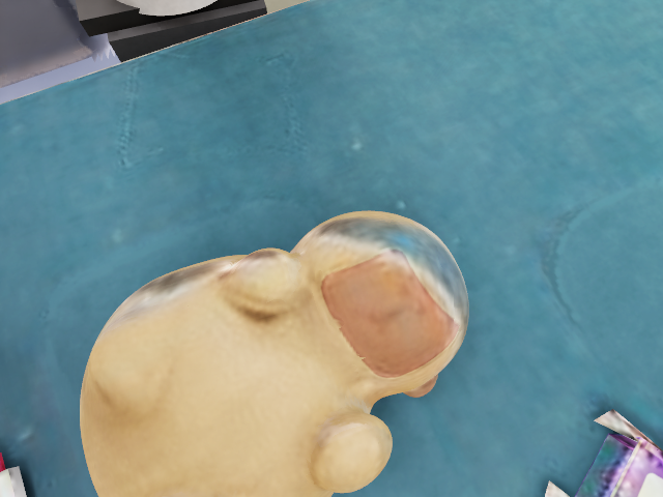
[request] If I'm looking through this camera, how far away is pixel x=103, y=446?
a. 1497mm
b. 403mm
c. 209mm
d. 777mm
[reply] c
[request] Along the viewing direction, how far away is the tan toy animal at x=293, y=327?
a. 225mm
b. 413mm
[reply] a
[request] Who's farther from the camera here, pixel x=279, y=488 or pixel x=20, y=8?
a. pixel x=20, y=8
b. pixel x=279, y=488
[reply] a
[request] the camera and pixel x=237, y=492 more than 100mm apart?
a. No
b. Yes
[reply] b
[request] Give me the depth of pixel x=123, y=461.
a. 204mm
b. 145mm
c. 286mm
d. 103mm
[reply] a
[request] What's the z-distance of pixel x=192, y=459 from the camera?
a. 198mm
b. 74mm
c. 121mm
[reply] a
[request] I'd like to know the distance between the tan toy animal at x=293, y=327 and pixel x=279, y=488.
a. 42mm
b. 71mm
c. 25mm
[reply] b
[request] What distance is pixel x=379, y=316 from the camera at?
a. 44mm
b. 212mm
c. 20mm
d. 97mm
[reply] b
